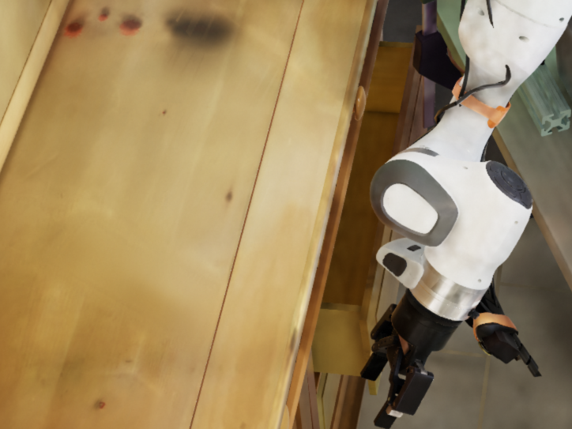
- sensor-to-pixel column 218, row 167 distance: 1.83 m
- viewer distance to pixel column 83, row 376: 1.67 m
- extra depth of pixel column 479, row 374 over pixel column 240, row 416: 1.00 m
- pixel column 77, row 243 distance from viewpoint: 1.78 m
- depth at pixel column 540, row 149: 1.97 m
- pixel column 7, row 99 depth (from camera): 1.86 m
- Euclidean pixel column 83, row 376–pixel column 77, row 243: 0.18 m
